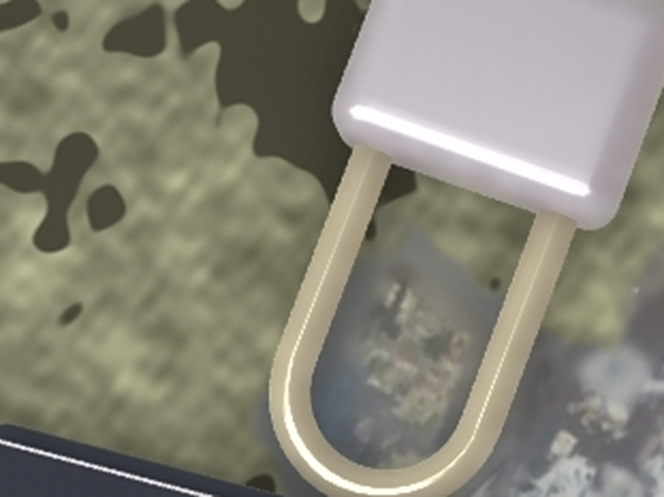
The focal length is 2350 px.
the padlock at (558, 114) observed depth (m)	0.442
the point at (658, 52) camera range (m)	0.444
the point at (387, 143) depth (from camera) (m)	0.448
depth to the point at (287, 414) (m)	0.446
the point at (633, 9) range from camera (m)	0.444
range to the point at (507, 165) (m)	0.442
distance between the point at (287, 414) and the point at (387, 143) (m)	0.055
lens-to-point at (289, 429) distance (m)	0.445
